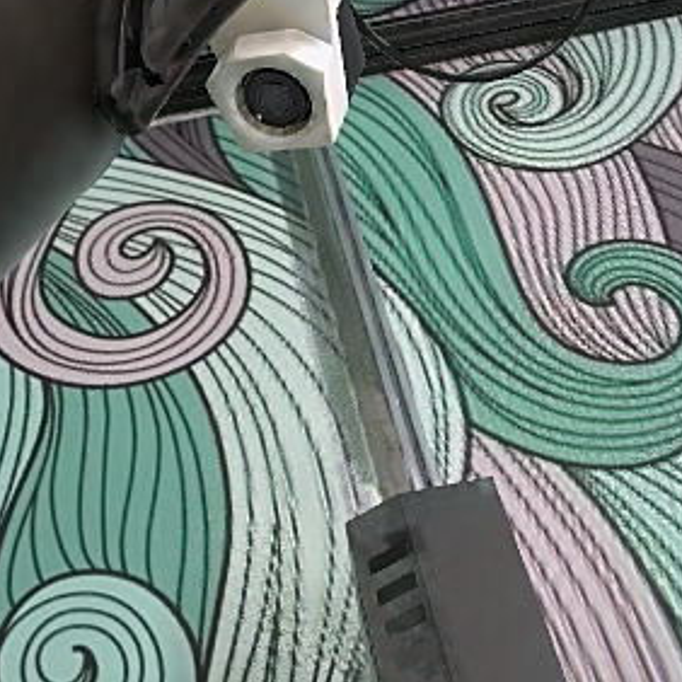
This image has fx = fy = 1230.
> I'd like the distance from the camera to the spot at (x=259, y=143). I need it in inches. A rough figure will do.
14 inches
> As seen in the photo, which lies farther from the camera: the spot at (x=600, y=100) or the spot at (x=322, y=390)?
the spot at (x=600, y=100)
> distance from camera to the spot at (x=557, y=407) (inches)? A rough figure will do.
28 inches
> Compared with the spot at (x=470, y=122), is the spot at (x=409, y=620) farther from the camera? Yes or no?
no
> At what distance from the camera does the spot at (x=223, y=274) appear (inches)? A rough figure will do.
32 inches
